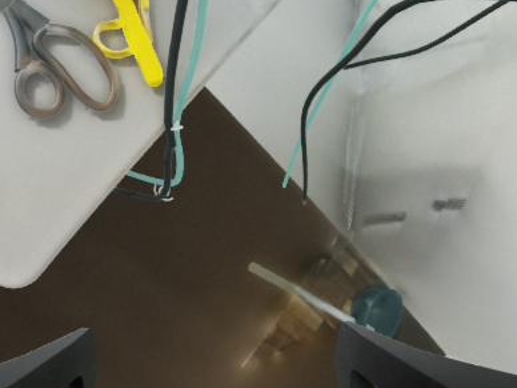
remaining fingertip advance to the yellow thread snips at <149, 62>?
27 centimetres.
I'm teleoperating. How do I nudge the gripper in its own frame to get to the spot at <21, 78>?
Left: 15 centimetres, up: 7 centimetres, forward: 22 centimetres.
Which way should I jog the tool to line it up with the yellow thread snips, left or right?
Left.
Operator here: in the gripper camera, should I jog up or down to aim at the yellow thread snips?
Up.
